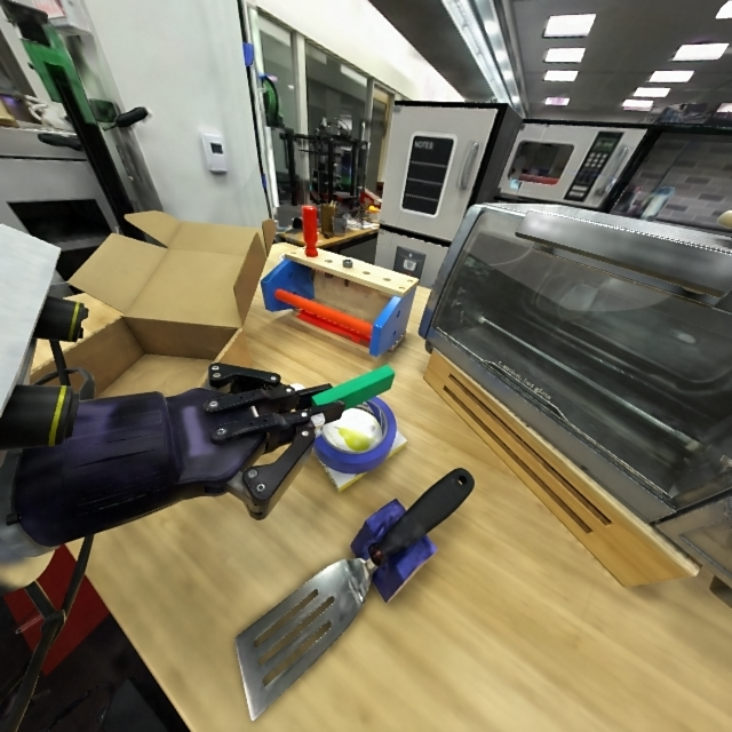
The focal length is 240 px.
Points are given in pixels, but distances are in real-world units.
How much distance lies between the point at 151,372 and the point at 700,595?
68.0 cm

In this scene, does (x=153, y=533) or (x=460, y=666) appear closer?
(x=460, y=666)

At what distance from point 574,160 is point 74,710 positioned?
186.1cm

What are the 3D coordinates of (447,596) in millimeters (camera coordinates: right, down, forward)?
(71, 200, 209)

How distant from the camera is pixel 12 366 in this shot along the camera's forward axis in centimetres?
7.0

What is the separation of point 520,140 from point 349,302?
0.665 meters

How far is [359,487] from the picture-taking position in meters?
0.269

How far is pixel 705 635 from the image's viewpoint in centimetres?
20.6

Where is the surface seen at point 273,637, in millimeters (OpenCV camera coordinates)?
(-68, 202, 179)

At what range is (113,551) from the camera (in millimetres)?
209

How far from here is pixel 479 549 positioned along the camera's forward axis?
0.776ft

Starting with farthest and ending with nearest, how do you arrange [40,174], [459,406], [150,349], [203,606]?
[40,174]
[150,349]
[459,406]
[203,606]

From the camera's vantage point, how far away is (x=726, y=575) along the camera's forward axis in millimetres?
172

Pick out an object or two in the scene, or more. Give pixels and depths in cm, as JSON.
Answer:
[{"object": "blue tape roll", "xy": [327, 451], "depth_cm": 25.7}, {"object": "green box", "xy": [380, 382], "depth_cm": 25.0}, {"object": "red toy screwdriver", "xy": [310, 219], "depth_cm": 41.0}, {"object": "spatula", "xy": [392, 541], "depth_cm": 19.6}, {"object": "wooden stand", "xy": [622, 555], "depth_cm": 21.9}]

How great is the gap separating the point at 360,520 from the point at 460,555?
0.100 meters

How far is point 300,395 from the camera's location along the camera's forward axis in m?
0.224

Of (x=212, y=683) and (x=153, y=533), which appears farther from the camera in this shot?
(x=153, y=533)

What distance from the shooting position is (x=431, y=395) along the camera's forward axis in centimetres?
38.4
